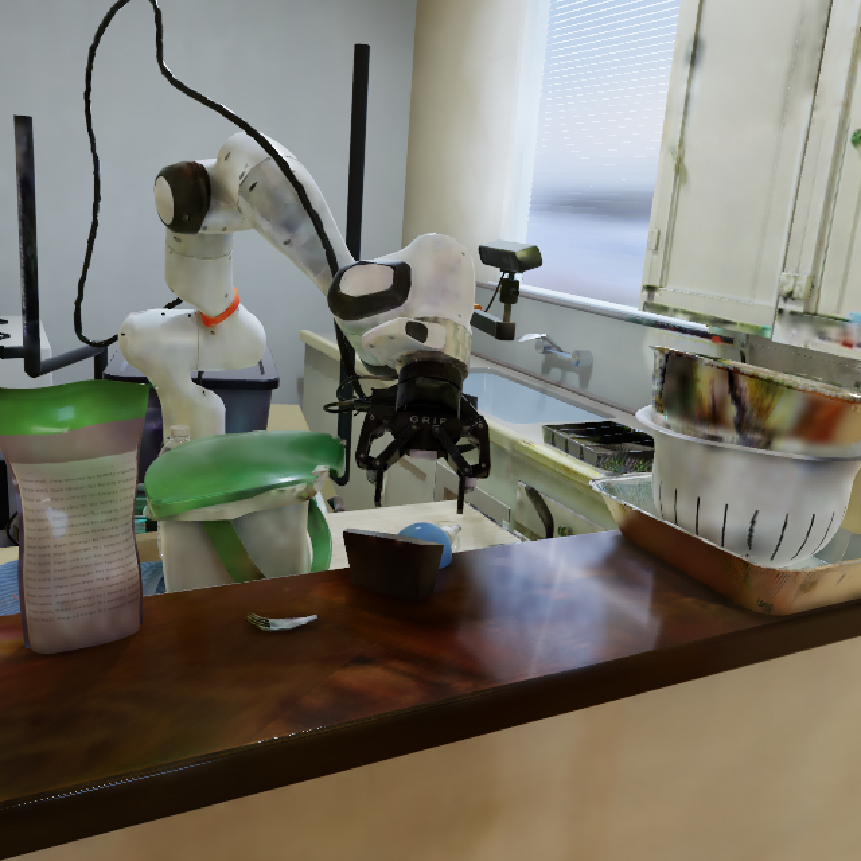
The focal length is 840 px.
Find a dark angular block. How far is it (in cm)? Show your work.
Position in the image: (408, 563)
Edges: (347, 555), (437, 575)
Size in pixels = √((437 - 347)² + (575 - 555)²) = 92 px
Physical size ≈ 9.2 cm
Depth = focal length · physical size / size in pixels = 840 · 9.2 / 92 = 84.0 cm
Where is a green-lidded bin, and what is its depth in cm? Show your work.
Position in the image: (249, 462)
Edges: (144, 485), (345, 442)
Size in pixels = √((345 - 144)² + (485 - 442)²) = 206 px
Physical size ≈ 25.4 cm
Depth = focal length · physical size / size in pixels = 840 · 25.4 / 206 = 103.6 cm
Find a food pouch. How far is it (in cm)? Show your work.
Position in the image: (97, 571)
Edges: (74, 382), (74, 649)
Size in pixels = 649 - 382 = 267 px
Physical size ≈ 21.9 cm
Depth = focal length · physical size / size in pixels = 840 · 21.9 / 267 = 68.9 cm
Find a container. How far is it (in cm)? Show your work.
Position in the image: (211, 513)
Edges: (147, 517), (315, 494)
Size in pixels = √((315 - 147)² + (517 - 494)²) = 170 px
Physical size ≈ 17.9 cm
Depth = focal length · physical size / size in pixels = 840 · 17.9 / 170 = 88.4 cm
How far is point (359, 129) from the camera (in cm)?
179.5
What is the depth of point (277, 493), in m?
0.895
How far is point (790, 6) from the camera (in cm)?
156.9
